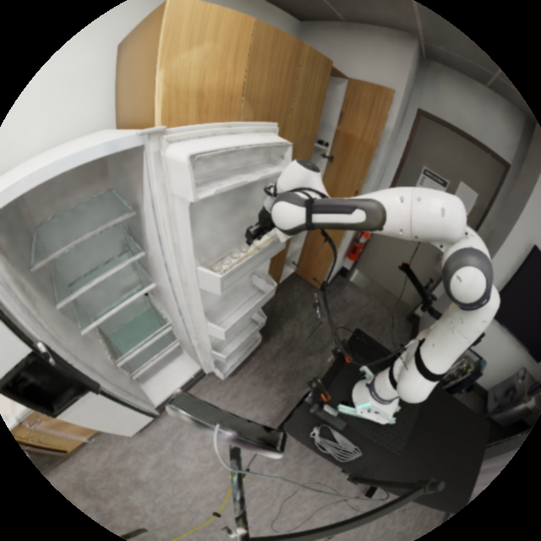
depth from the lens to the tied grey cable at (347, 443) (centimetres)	56
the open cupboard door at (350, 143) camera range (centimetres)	137
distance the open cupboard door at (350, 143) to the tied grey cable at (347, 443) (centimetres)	186
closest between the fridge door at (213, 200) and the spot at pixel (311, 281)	fridge door at (213, 200)
